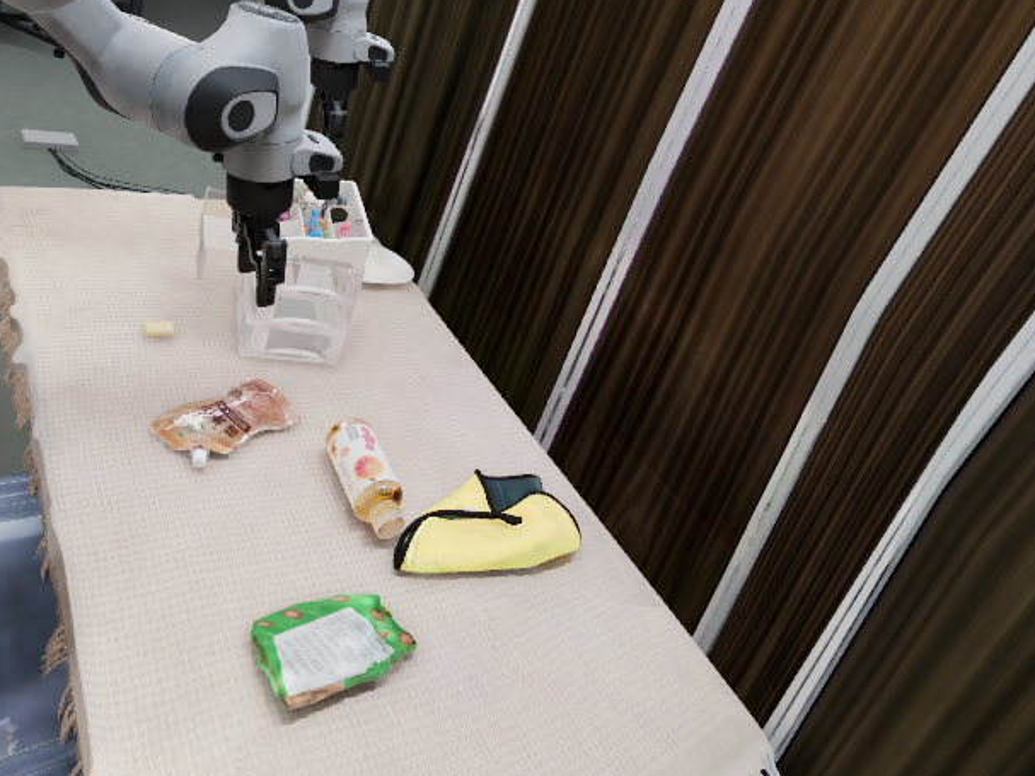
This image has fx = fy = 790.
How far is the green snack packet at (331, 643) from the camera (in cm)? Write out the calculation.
Physical size ≈ 15.0 cm
Edge pixels: (262, 669), (393, 620)
Size in pixels = √((393 − 262)² + (669 − 620)²) = 140 px
Depth = focal length × physical size / size in pixels = 790 × 15.0 / 140 = 84.6 cm
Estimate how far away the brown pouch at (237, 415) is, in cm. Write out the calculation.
Physical size ≈ 18.4 cm
Edge pixels: (167, 443), (286, 397)
Size in pixels = √((286 − 167)² + (443 − 397)²) = 128 px
Depth = focal length × physical size / size in pixels = 790 × 18.4 / 128 = 113.6 cm
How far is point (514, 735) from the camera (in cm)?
84.7
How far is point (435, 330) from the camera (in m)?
1.509
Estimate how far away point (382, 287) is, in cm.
158.0
